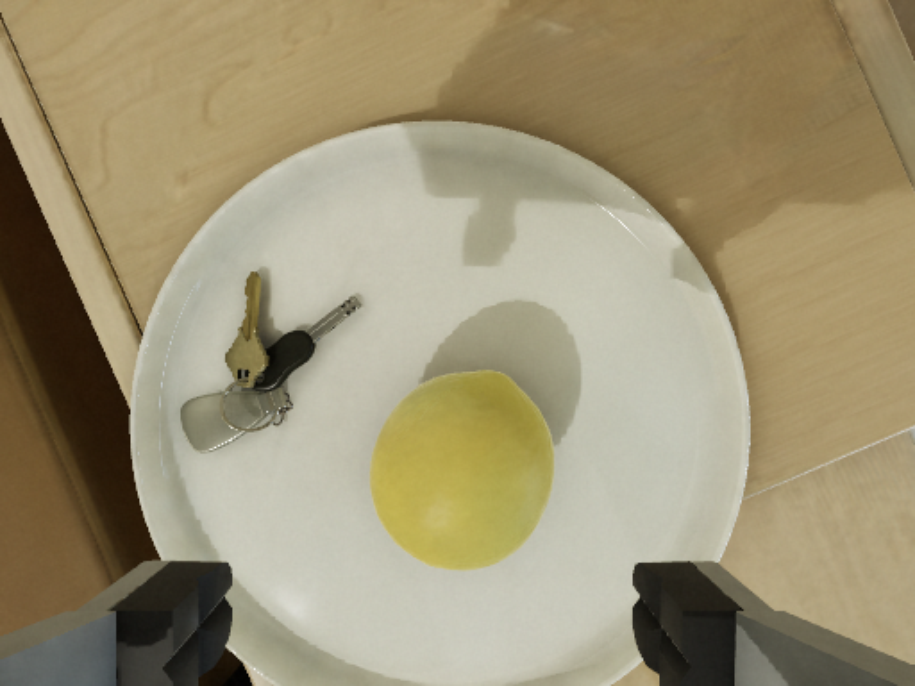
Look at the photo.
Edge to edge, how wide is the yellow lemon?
0.065m
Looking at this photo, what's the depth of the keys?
0.194m
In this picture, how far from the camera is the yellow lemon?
0.137m
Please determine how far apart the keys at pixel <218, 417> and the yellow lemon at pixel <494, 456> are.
0.135m
